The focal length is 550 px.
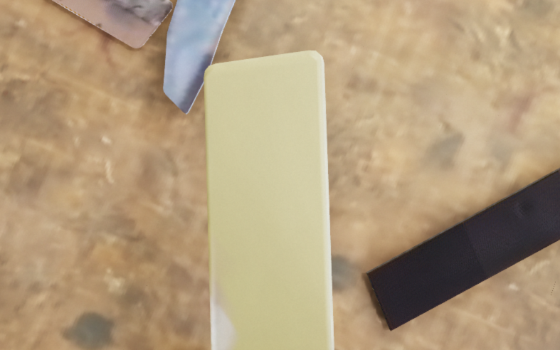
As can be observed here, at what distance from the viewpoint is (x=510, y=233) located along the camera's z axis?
0.446 ft

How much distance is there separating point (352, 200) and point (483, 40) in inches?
2.07

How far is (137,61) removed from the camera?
0.140m

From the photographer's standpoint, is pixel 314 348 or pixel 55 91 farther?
pixel 55 91

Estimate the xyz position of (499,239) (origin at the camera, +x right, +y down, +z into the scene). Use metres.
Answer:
(0.054, 0.016, 0.136)

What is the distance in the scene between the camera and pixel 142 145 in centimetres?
13.9

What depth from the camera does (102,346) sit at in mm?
138

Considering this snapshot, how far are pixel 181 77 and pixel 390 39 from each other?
0.054 metres

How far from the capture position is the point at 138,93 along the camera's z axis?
0.140 metres

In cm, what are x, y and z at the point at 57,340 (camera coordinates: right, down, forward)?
(-5.6, 4.2, 13.9)

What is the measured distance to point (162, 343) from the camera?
0.138 meters

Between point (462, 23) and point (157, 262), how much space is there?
0.098 m

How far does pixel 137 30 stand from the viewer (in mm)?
138

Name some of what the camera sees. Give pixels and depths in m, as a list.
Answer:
- black strip (460, 242): 0.136 m
- pale yellow-green strip (275, 218): 0.087 m

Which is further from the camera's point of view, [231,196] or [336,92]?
[336,92]

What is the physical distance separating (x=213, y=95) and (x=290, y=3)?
0.063 meters

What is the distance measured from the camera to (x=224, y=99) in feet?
0.284
